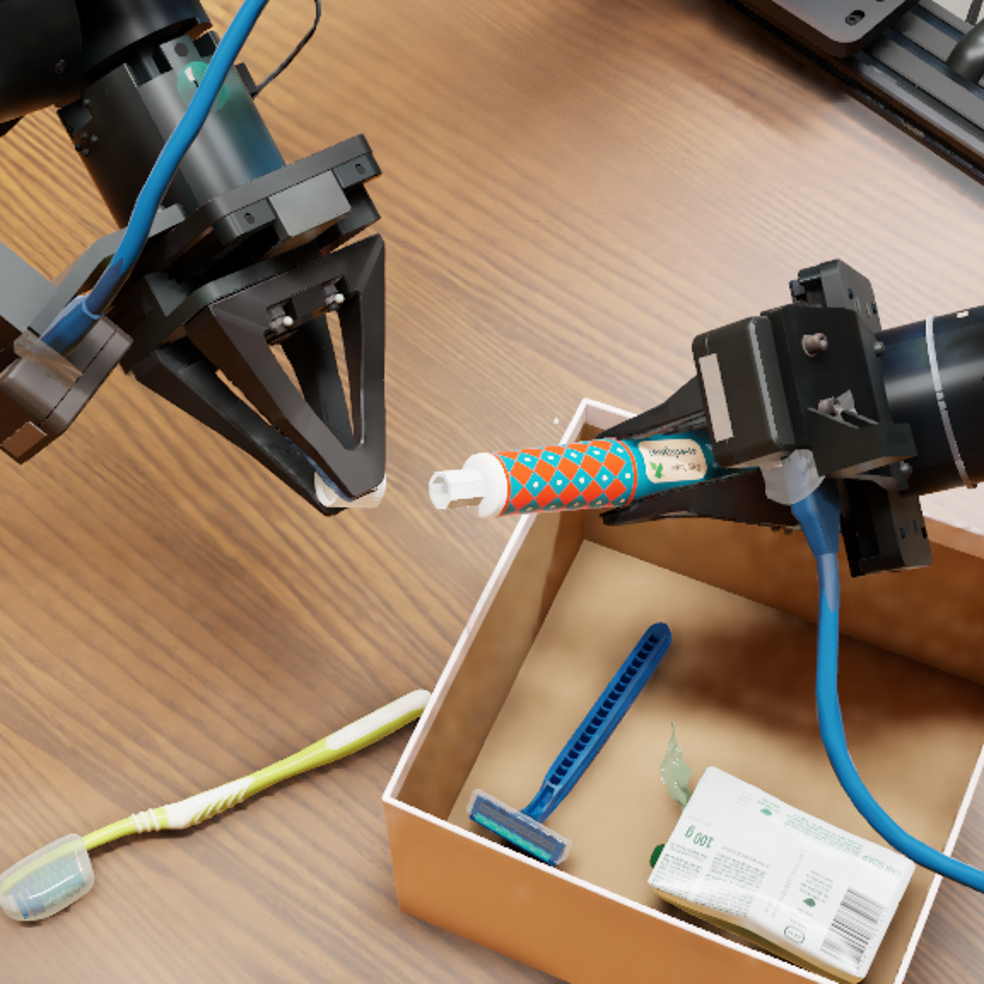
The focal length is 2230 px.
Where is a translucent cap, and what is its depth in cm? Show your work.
Position in the image: (57, 870)
Opposite edges: (1, 907), (88, 857)
Size in pixels = √((88 − 1)² + (907 − 857)²) = 100 px
Real size ≈ 3.8 cm
Depth = focal length × real size / size in pixels = 2230 × 3.8 / 100 = 84.7 cm
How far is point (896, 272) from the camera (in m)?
1.01
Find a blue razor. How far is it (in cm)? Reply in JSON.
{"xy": [602, 713], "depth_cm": 88.9}
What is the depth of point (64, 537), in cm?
96.4
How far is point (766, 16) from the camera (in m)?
1.07
